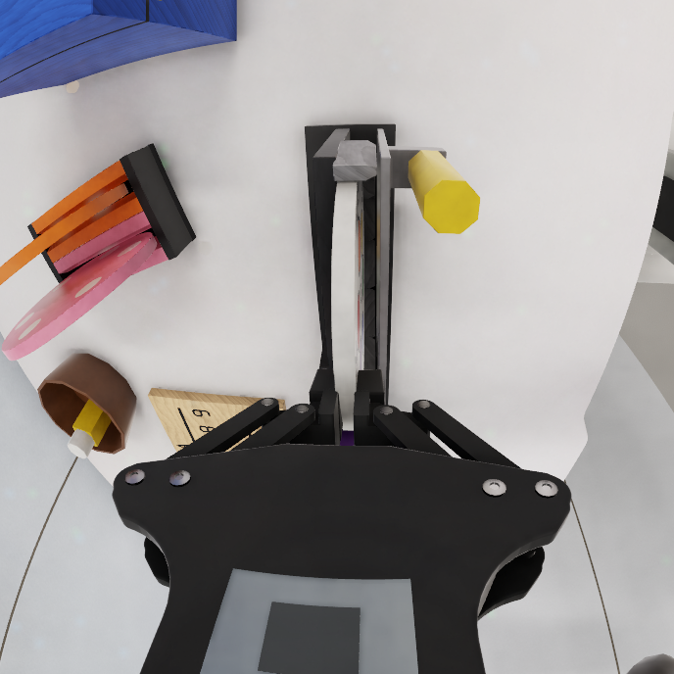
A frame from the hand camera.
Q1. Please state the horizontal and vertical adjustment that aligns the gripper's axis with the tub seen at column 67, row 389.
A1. Left: 27.9 centimeters, then down: 8.5 centimeters.

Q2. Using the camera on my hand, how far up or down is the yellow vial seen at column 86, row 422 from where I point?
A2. Down: 9.3 centimeters.

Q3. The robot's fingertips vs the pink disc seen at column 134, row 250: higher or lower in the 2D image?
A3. Lower.

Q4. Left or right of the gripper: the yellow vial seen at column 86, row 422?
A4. Left.

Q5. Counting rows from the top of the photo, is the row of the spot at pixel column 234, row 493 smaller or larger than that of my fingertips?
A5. Larger.

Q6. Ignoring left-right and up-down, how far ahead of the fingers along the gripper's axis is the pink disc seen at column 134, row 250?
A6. 3.8 centimeters.

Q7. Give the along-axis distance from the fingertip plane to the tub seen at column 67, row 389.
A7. 11.8 centimeters.

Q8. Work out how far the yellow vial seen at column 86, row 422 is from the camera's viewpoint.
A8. 23.6 centimeters.

